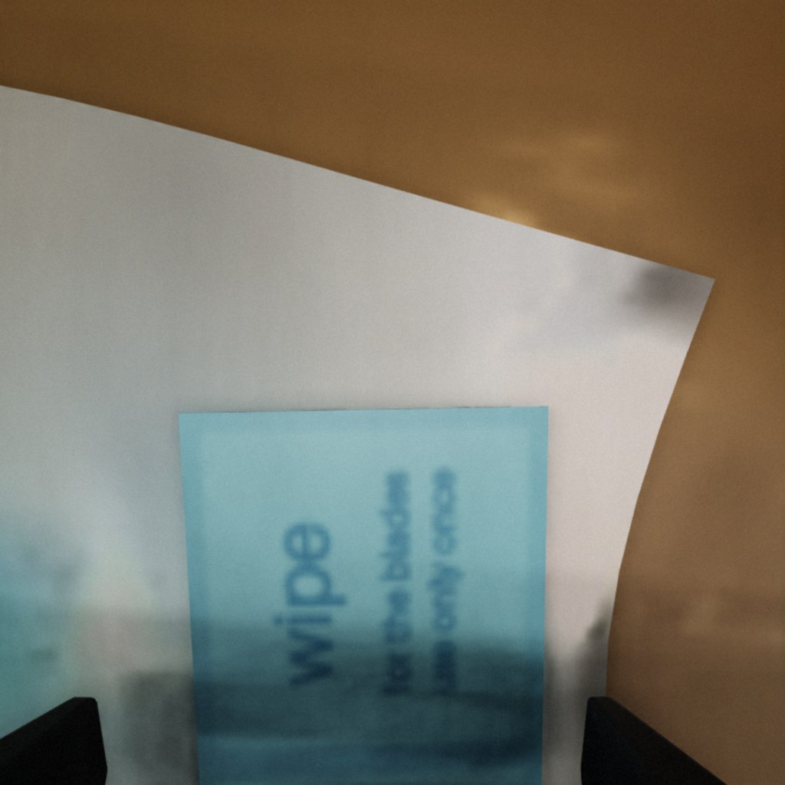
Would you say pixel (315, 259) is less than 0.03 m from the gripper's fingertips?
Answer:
No.
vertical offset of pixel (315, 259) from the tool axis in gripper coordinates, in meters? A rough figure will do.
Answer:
up 0.06
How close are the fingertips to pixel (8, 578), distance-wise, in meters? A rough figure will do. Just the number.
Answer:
0.05
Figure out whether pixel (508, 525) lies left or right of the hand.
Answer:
right
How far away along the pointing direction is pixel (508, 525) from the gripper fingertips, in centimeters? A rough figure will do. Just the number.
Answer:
1
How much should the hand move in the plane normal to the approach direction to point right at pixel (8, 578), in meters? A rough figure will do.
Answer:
left 0.05 and up 0.02
